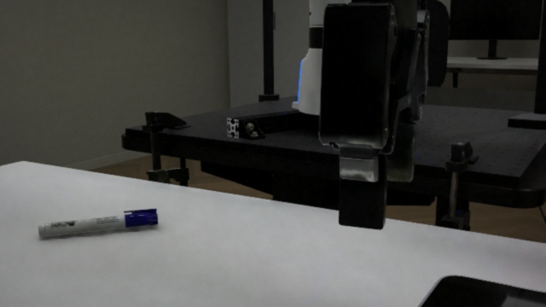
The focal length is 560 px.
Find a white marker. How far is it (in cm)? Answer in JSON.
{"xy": [60, 227], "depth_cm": 63.1}
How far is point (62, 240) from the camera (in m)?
0.622
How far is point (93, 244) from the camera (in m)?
0.611
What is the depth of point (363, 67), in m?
0.226
